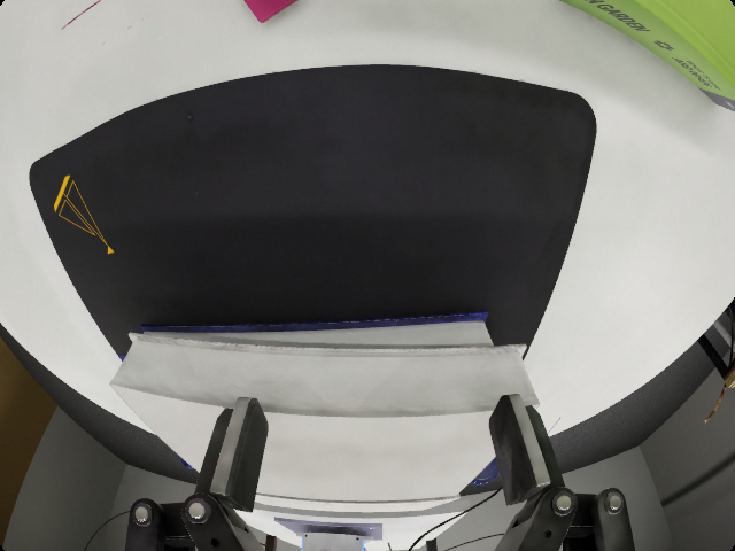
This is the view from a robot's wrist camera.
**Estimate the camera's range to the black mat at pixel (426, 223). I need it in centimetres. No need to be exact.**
16 centimetres

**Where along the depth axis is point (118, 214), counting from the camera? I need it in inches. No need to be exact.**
6 inches

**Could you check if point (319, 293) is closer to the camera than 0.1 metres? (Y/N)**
N

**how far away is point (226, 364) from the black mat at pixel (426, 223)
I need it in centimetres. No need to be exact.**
13 centimetres

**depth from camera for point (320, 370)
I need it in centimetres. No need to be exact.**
15 centimetres

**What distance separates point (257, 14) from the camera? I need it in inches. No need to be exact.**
4 inches

